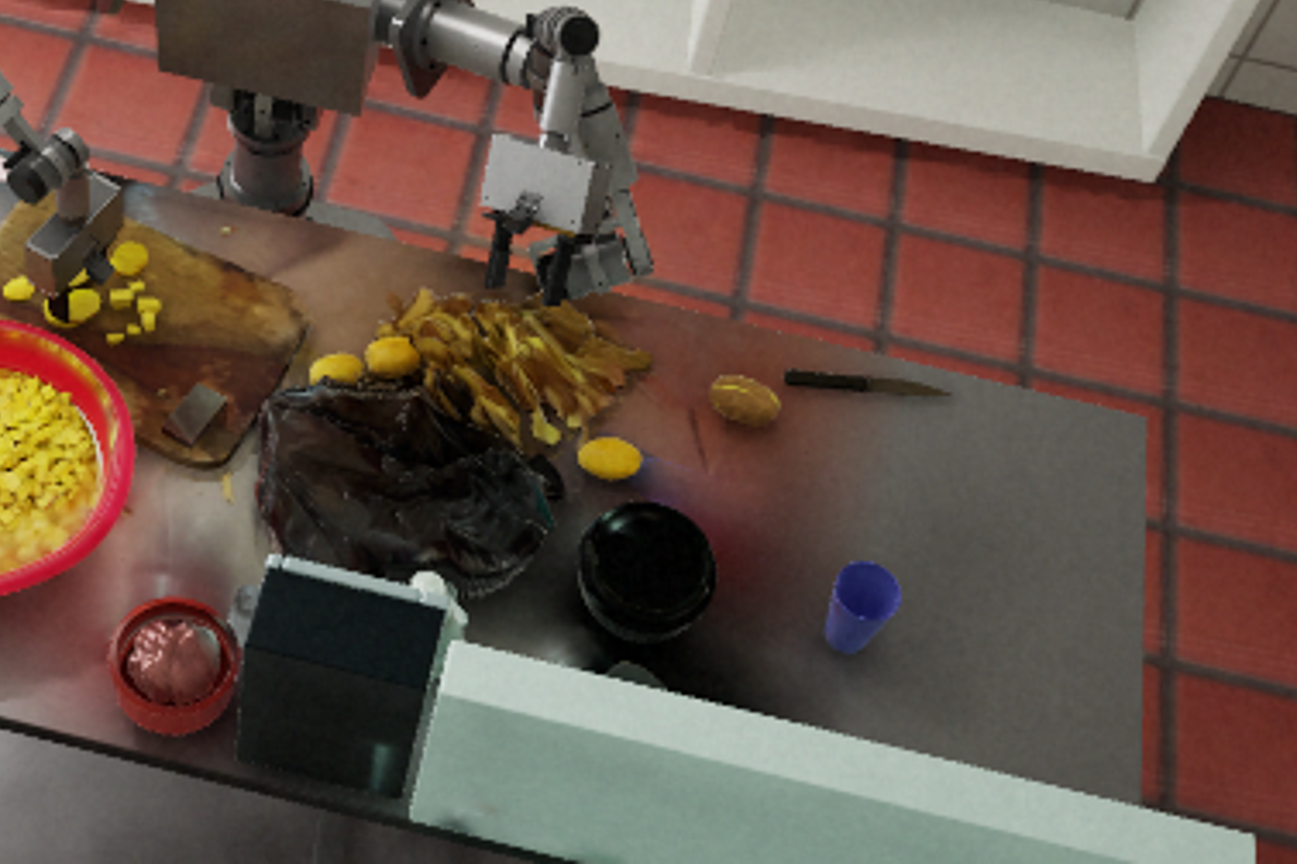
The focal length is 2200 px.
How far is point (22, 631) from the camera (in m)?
2.662
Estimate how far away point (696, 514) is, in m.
2.852
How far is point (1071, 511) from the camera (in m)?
2.910
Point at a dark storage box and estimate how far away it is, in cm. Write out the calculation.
Position in the image: (311, 631)
Edge pixels: (244, 653), (426, 698)
Size in the image = √((426 − 244)² + (698 − 653)²) = 187 px
True size ≈ 20.0 cm
Distance from the camera = focal length × true size ÷ size in the image = 2200 × 20.0 ÷ 187 = 235.3 cm
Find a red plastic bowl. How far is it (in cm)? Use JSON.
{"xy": [67, 373], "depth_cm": 277.8}
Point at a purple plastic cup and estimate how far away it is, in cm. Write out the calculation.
Position in the image: (861, 617)
Edge pixels: (826, 634), (888, 571)
Size in the image = √((888 − 826)² + (634 − 571)²) = 88 px
True size ≈ 11.2 cm
Distance from the camera = focal length × true size ÷ size in the image = 2200 × 11.2 ÷ 88 = 280.0 cm
